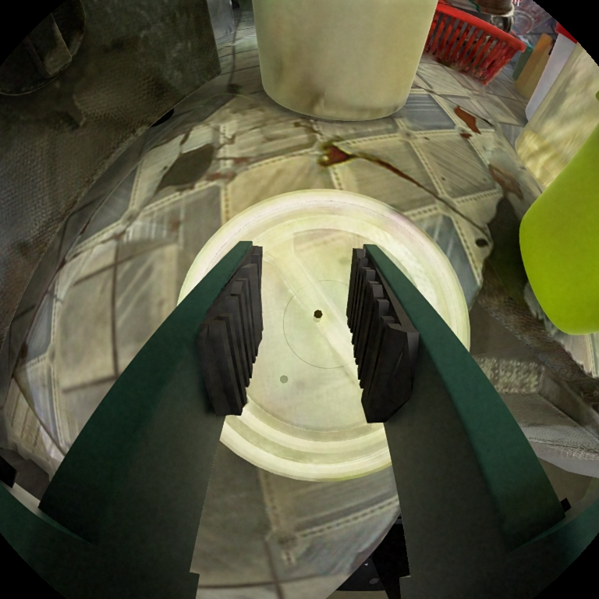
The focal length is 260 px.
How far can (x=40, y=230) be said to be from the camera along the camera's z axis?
0.302 ft

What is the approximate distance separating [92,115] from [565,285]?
0.273m

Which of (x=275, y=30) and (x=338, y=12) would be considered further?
(x=275, y=30)

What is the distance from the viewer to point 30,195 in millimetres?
76

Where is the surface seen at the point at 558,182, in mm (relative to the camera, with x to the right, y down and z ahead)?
(148, -67, 86)

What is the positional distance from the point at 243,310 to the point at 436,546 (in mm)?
52

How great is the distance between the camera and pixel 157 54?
9.0 cm

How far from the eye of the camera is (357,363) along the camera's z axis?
0.206ft

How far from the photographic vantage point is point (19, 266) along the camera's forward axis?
0.284 feet

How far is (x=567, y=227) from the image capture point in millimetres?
80

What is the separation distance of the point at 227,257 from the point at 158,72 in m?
0.152

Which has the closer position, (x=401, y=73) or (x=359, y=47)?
(x=359, y=47)

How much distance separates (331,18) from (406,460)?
18.0cm

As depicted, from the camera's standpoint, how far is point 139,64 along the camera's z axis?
0.282 feet

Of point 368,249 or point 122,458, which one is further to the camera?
point 368,249

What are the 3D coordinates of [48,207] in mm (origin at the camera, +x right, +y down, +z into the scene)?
(-140, -51, 91)

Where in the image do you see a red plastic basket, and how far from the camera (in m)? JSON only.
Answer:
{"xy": [484, 79], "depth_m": 0.194}

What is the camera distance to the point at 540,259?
105mm
